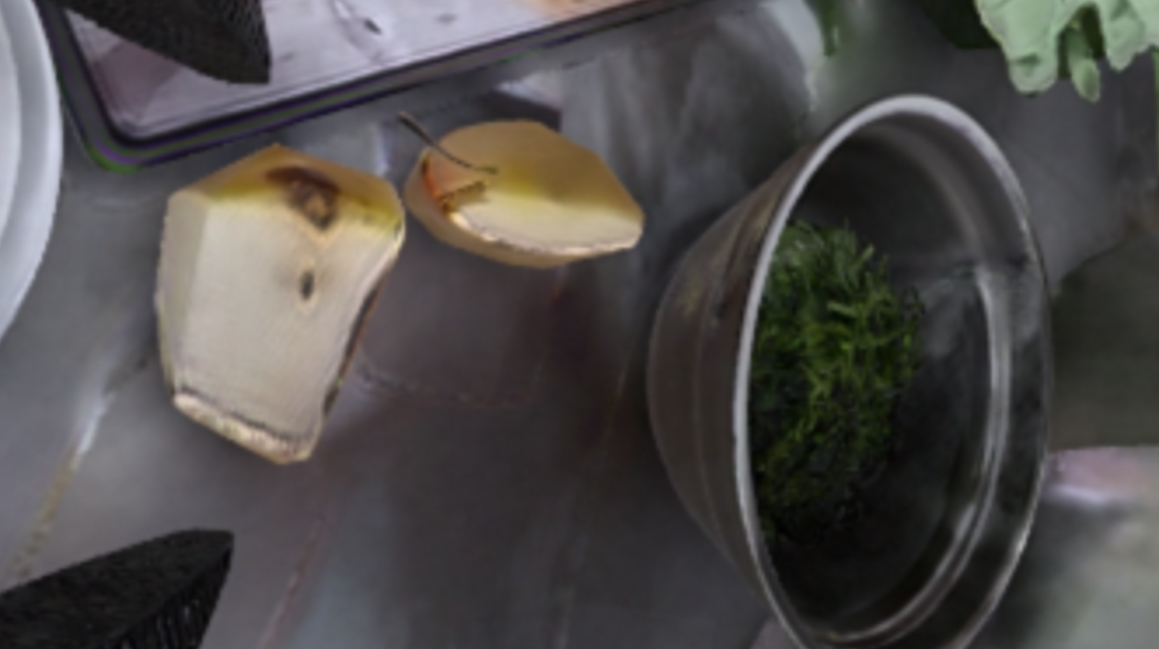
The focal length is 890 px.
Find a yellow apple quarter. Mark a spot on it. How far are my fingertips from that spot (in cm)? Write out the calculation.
Where the fingertips would meet: at (271, 305), depth: about 20.1 cm
Yellow apple quarter: at (574, 207), depth: about 25.3 cm
Ahead = object depth - fingertip depth = 25.3 - 20.1 = 5.2 cm
Right of the fingertips: about 6.7 cm
Down from the fingertips: about -2.6 cm
Straight-line distance = sqrt(ahead^2 + right^2 + down^2) = sqrt(5.2^2 + 6.7^2 + (-2.6)^2) = 8.9 cm
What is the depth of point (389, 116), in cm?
25.9
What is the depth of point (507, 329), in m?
0.28
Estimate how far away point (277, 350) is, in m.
0.20
